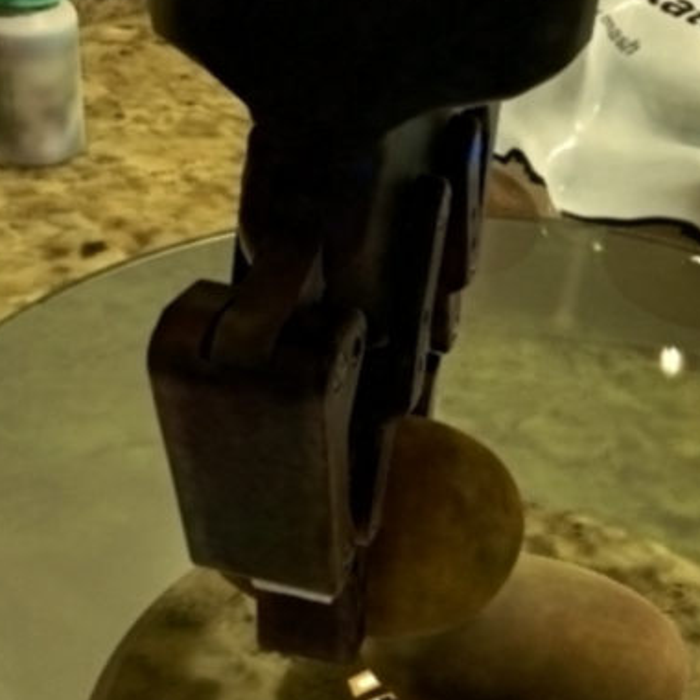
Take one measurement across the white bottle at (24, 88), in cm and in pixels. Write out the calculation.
True size ≈ 6.9 cm
Edges: (20, 7), (29, 169)
Size in the image = √((29 − 20)² + (169 − 7)²) = 162 px
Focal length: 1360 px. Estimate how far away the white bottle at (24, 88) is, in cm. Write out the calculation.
Distance = focal length × true size / size in the image = 1360 × 6.9 / 162 = 57.9 cm
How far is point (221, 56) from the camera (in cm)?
20.2
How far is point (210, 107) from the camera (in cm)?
66.0
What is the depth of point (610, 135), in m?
0.532
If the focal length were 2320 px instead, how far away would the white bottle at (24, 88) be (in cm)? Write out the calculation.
Distance = focal length × true size / size in the image = 2320 × 6.9 / 162 = 98.8 cm
